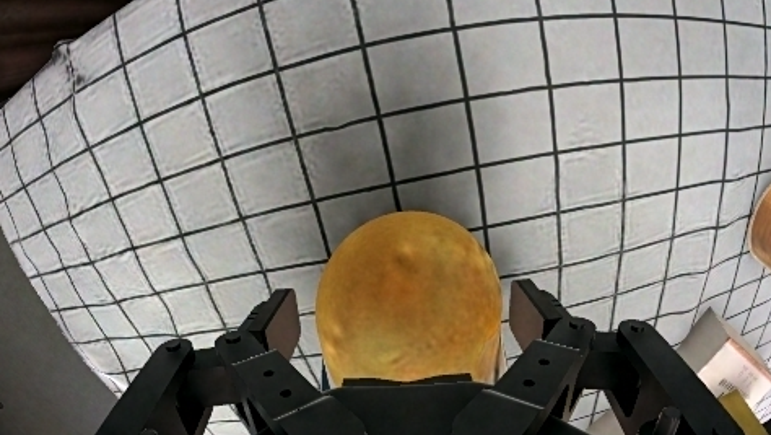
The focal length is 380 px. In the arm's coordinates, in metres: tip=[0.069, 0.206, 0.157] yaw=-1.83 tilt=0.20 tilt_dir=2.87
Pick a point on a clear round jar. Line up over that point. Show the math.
Clear round jar: pixel (768, 228)
Where the gripper would land: (401, 232)
Offset right in the picture: about 0.284 m
Offset up in the picture: about -0.001 m
Picture right, in the arm's axes = (cos(yaw), sin(yaw)) = (cos(-1.83), sin(-1.83)) = (-0.256, -0.967)
Picture up, in the arm's axes = (-sin(yaw), cos(yaw)) = (0.967, -0.256)
Move = offset right * picture right + offset up * picture up = 0.284 * (-0.256, -0.967) + (-0.001) * (0.967, -0.256) = (-0.074, -0.274) m
New position = tip + move = (0.069, 0.206) + (-0.074, -0.274) = (-0.005, -0.068) m
Length of the move = sqrt((-0.074)^2 + (-0.274)^2) = 0.284 m
Lined up before the move (within 0.02 m)? 0.284 >= 0.02, so no
